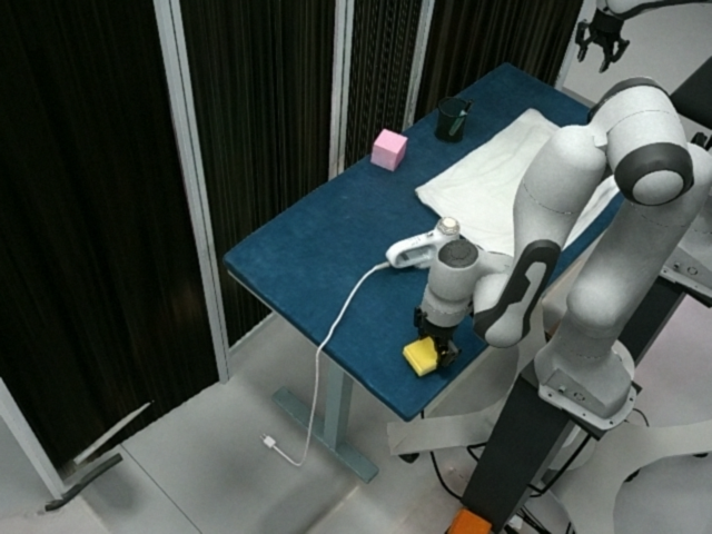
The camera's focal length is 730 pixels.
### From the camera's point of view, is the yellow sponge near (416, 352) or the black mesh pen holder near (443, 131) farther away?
The black mesh pen holder is the farther one.

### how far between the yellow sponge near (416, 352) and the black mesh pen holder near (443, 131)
roughly 0.75 m

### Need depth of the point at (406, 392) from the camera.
Looks like 1.53 m.

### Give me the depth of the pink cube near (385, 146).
1.92 m or so.

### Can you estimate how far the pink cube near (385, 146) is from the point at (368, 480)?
My estimate is 0.97 m.

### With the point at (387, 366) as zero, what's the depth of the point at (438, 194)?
0.33 m more distance.

